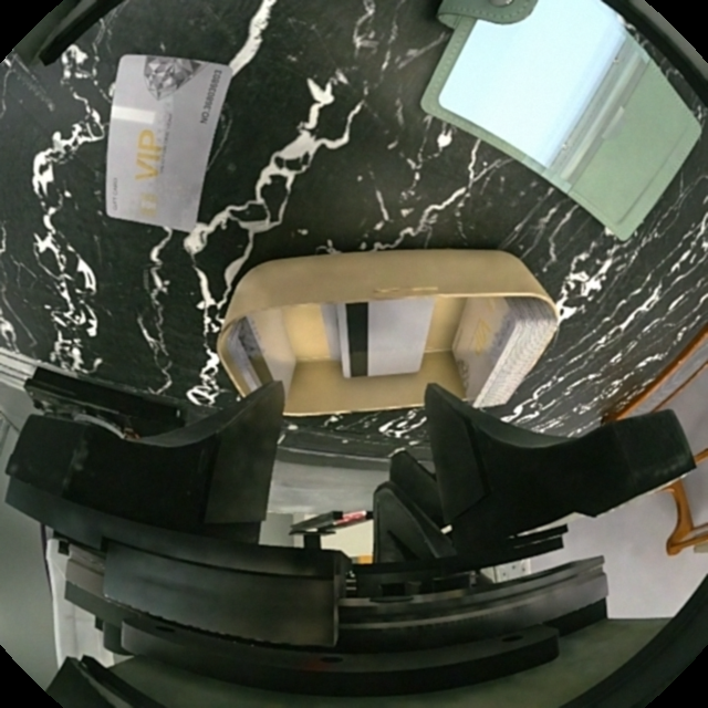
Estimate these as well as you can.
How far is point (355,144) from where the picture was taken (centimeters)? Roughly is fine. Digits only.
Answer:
12
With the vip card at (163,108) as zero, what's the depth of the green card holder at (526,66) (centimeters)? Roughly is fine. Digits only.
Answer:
-2
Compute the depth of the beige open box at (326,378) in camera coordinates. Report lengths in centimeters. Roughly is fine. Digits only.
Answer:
22
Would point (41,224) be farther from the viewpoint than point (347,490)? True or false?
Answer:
false
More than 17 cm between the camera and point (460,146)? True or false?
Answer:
false
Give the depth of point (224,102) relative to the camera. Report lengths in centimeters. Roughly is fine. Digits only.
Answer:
9
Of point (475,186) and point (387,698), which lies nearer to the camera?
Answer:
point (387,698)
